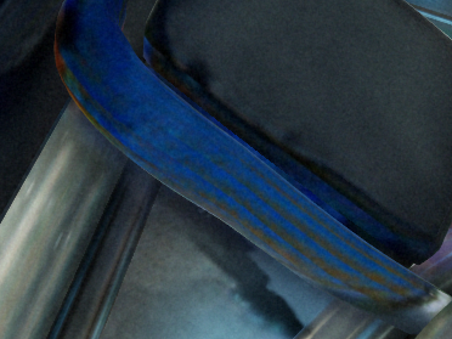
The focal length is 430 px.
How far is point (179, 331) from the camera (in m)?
0.143
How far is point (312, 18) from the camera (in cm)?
17.8
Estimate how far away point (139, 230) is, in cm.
15.6
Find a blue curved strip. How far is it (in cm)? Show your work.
Pixel: (243, 188)
Edge pixels: (63, 2), (384, 321)
Size in pixels = sqrt((384 - 63)**2 + (321 - 2)**2) = 453 px
Actual size ~ 14.5 cm
Depth = focal length * actual size / size in pixels = 430 * 14.5 / 453 = 13.8 cm
